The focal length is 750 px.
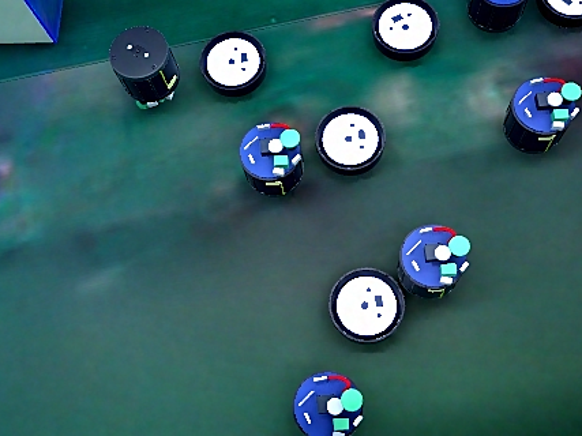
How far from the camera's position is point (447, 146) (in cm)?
71.6

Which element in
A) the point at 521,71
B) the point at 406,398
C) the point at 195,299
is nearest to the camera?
the point at 406,398

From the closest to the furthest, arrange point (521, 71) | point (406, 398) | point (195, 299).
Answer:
point (406, 398), point (195, 299), point (521, 71)

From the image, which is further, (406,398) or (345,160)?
(345,160)

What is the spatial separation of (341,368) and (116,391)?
201 mm

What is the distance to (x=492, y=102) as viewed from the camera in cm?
72.7

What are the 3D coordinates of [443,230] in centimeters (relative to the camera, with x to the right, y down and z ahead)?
(13.0, 1.1, 63.4)

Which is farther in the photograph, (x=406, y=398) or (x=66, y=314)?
(x=66, y=314)

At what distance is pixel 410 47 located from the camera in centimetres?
73.4

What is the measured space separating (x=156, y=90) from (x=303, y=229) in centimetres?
19.3

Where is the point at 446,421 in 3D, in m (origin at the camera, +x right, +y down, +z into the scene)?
(0.133, 0.175, 0.638)

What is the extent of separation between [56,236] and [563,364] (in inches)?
18.88

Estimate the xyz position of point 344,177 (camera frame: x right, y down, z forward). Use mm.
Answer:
(51, -38, 715)

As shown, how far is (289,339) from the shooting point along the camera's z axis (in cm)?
67.1

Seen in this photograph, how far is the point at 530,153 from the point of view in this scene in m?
0.703

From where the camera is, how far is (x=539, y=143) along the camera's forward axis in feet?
2.236

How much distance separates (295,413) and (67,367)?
0.221m

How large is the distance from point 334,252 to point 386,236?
5.1 cm

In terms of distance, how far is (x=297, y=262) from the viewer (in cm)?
69.3

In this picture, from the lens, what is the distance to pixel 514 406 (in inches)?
25.08

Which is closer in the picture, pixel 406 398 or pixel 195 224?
pixel 406 398

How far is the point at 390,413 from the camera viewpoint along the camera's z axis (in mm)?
644

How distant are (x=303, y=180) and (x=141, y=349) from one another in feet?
0.712
